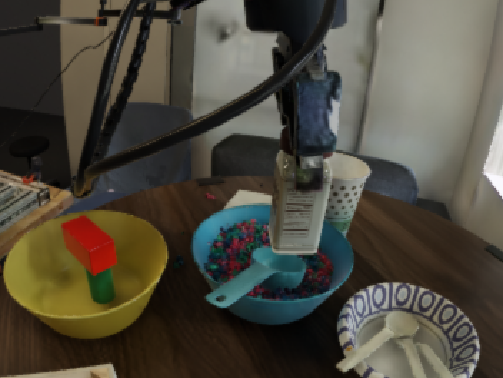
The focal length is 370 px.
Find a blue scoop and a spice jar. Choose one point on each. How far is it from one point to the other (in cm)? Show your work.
Blue scoop: pixel (263, 258), depth ≈ 41.5 cm
Spice jar: pixel (296, 219), depth ≈ 30.9 cm
Difference across the image ≈ 6.1 cm
Depth difference = 41.5 - 30.9 = 10.6 cm
Distance = √(difference across the image² + depth difference²) = √(6.1² + 10.6²) = 12.2 cm
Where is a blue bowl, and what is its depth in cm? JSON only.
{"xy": [262, 314], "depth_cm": 34.1}
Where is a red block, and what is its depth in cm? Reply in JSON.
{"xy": [100, 254], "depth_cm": 31.5}
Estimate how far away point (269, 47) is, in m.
1.81
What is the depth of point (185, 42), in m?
1.88
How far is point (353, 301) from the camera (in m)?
0.36
